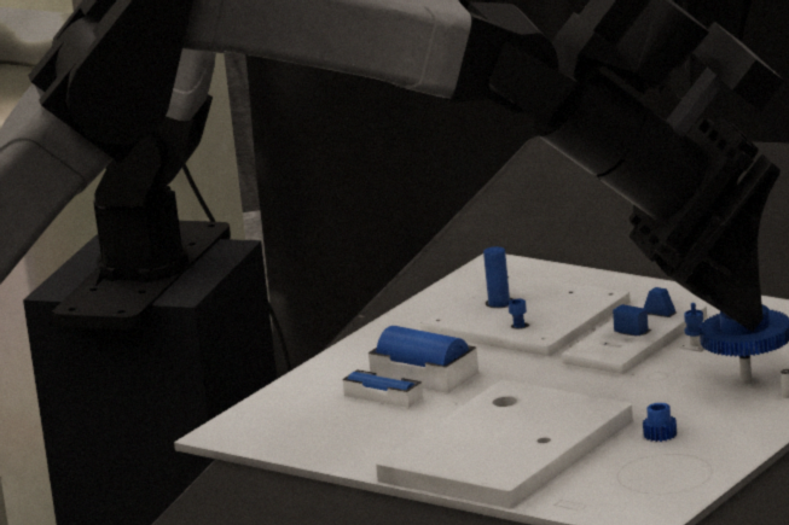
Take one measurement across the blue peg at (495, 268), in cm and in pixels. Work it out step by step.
Real span ≈ 4.3 cm
Edge pixels: (493, 247), (499, 306)
Span in the image = √((499 - 493)² + (306 - 247)²) = 59 px
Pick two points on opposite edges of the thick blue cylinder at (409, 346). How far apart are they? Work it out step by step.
Real span ≈ 6.0 cm
Edge pixels: (378, 340), (460, 356)
Span in the image = √((460 - 378)² + (356 - 340)²) = 84 px
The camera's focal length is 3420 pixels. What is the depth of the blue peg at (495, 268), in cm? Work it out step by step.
Depth = focal length × real span / span in the image = 3420 × 4.3 / 59 = 249.3 cm
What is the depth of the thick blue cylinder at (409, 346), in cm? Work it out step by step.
Depth = focal length × real span / span in the image = 3420 × 6.0 / 84 = 244.3 cm
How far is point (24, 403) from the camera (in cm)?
372.0
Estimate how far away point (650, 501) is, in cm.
217.0
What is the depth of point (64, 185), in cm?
211.6
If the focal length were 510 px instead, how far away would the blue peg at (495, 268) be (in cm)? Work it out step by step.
Depth = focal length × real span / span in the image = 510 × 4.3 / 59 = 37.2 cm
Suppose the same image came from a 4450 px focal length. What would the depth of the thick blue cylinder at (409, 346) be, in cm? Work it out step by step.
Depth = focal length × real span / span in the image = 4450 × 6.0 / 84 = 317.9 cm
